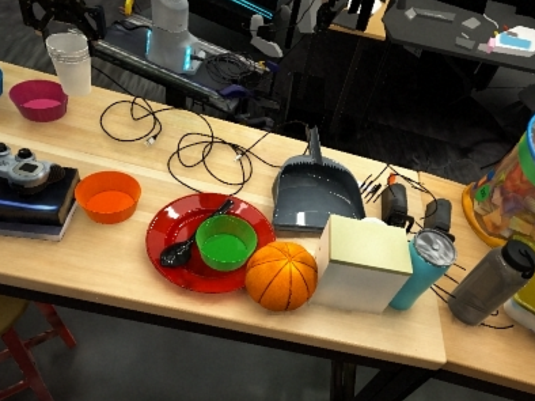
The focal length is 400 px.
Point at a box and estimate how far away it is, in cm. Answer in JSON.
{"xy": [355, 246], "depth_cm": 72.9}
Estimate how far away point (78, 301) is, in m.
0.771
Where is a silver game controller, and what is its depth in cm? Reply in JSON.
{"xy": [21, 167], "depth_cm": 71.1}
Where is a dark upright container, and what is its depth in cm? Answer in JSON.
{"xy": [519, 260], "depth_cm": 73.5}
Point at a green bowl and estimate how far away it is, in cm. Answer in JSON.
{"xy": [224, 233], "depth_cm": 86.2}
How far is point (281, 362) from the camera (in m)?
1.703
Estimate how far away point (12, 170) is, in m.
0.703
